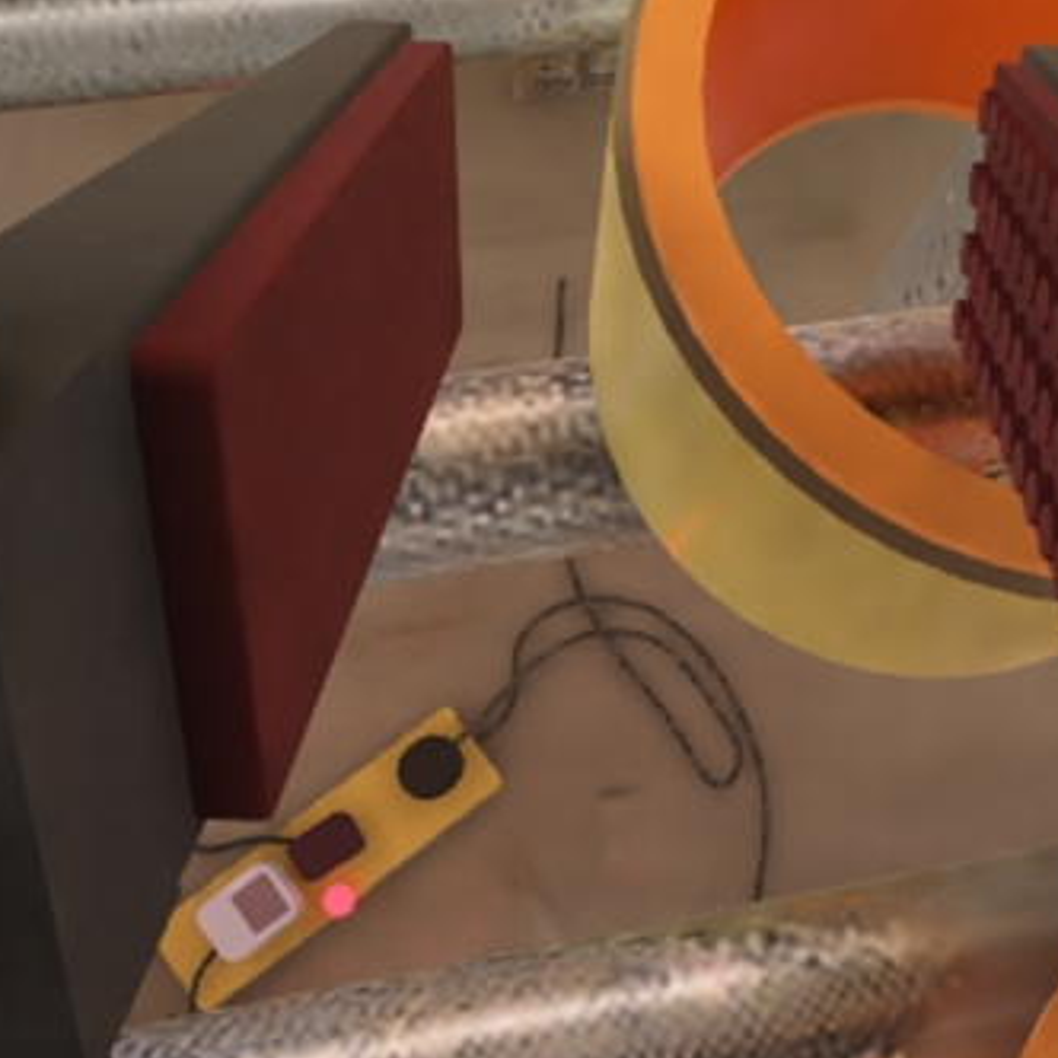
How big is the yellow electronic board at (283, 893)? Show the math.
Real size ≈ 19.2 cm
Edges: (176, 974), (477, 747)
Size in the image = √((477 − 176)² + (974 − 747)²) = 377 px
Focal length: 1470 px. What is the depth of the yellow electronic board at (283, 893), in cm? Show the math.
Depth = focal length × real size / size in the image = 1470 × 19.2 / 377 = 74.9 cm
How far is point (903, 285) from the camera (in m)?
0.601
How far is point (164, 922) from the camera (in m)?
0.057
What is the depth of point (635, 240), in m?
0.120
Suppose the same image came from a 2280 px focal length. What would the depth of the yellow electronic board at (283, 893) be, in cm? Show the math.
Depth = focal length × real size / size in the image = 2280 × 19.2 / 377 = 116.1 cm
